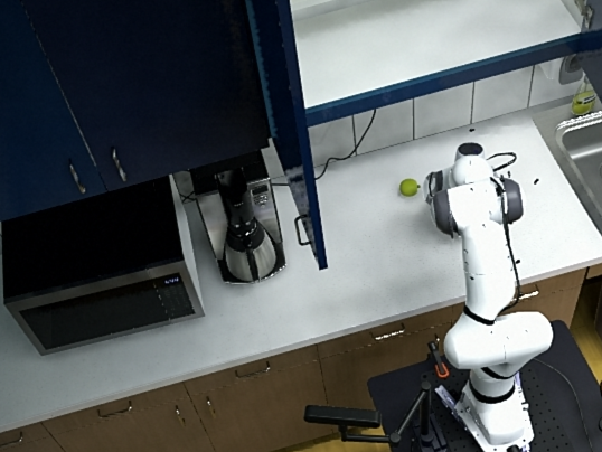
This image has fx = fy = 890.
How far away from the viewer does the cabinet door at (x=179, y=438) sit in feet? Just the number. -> 9.8
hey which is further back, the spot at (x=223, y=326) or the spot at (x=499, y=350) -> spot at (x=223, y=326)
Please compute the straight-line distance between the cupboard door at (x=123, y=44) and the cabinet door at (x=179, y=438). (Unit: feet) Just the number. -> 5.0
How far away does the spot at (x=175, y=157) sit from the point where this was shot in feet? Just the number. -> 7.4
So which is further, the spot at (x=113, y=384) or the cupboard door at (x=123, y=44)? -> spot at (x=113, y=384)
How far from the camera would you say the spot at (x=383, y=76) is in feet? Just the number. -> 7.6
